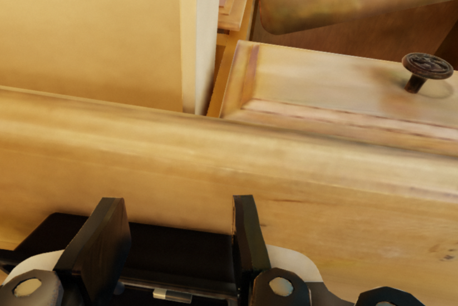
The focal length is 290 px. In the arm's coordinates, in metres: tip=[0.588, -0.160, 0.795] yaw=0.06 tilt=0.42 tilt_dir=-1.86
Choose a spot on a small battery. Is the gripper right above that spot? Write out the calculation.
Small battery: at (174, 295)
Where the gripper would land: above the image
Offset right in the image ~ -0.036 m
Offset up in the image ~ -0.227 m
Image right, in the arm's axes = (cos(yaw), sin(yaw)) = (cos(0.06), sin(0.06)) = (0.998, 0.060)
Image up, in the arm's axes = (-sin(yaw), cos(yaw)) = (-0.060, 0.998)
Move = offset right * image right + offset up * image up = -0.036 * (0.998, 0.060) + (-0.227) * (-0.060, 0.998) = (-0.022, -0.229) m
Target = tip + move = (0.588, -0.160) + (-0.022, -0.229) = (0.566, -0.389) m
Distance to move = sqrt((-0.022)**2 + (-0.229)**2) = 0.230 m
Lined up (within 0.02 m)? 0.230 >= 0.02, so no
